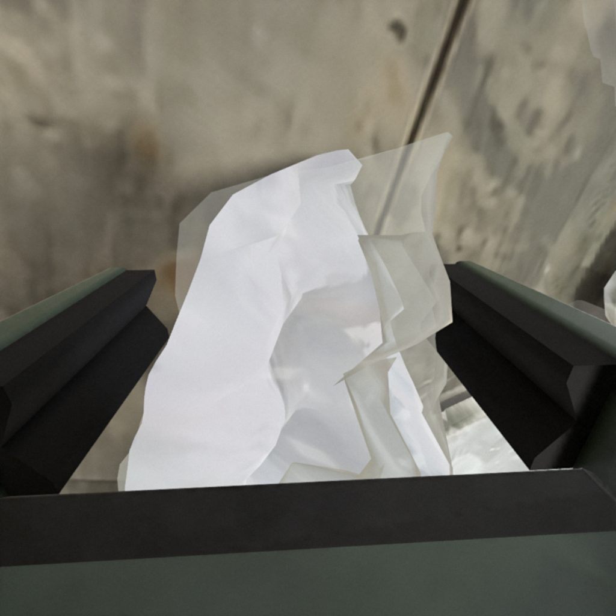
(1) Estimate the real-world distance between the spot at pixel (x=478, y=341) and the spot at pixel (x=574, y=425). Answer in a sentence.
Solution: I get 2.6 cm.
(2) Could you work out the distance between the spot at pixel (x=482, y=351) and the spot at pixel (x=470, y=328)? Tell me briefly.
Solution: Somewhere around 0.8 cm.
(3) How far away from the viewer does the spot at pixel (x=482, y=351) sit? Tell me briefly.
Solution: Roughly 7.0 cm.
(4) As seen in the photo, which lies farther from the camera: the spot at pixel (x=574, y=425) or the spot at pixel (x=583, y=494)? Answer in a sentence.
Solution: My answer is the spot at pixel (x=574, y=425).
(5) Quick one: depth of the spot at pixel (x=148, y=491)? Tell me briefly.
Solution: Depth: 2.6 cm.
